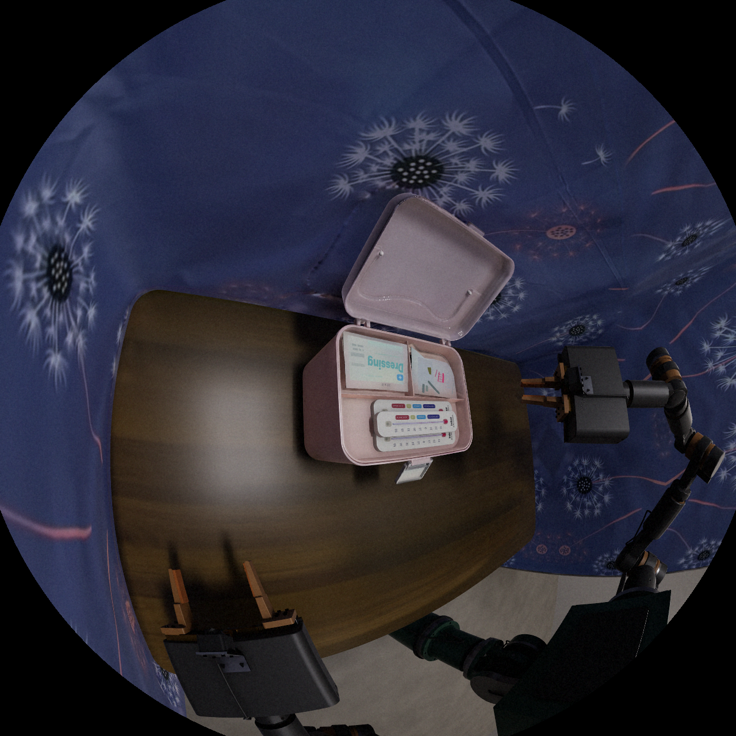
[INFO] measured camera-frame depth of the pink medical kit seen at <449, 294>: 382 millimeters
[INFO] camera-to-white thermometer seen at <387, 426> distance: 313 millimeters
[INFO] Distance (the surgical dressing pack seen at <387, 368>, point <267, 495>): 238 millimeters
